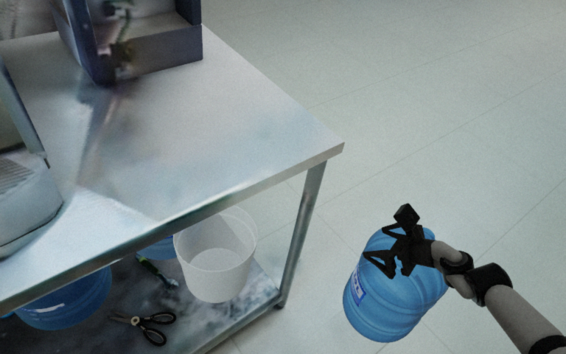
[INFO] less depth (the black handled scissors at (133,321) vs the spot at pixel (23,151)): the spot at pixel (23,151)
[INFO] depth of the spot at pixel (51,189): 56.6 cm
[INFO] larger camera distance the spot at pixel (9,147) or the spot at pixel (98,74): the spot at pixel (98,74)
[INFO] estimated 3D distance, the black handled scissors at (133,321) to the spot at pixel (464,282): 95.0 cm
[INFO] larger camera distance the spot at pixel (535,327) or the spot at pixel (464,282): the spot at pixel (464,282)
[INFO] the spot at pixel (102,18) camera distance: 80.6 cm
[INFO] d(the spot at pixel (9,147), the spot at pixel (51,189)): 8.9 cm
